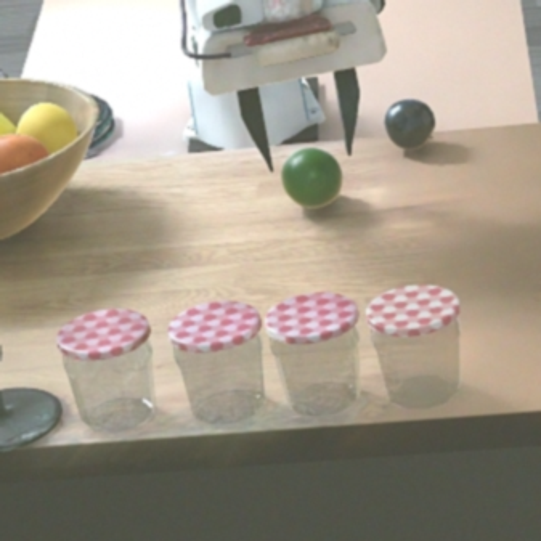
Between the glass jar at [432, 381] and the green lemon at [315, 174], the one more in the foreground is the glass jar.
As the crow flies, the glass jar at [432, 381] to the green lemon at [315, 174] is 1.5 ft.
The green lemon at [315, 174] has a width of 0.2 ft.
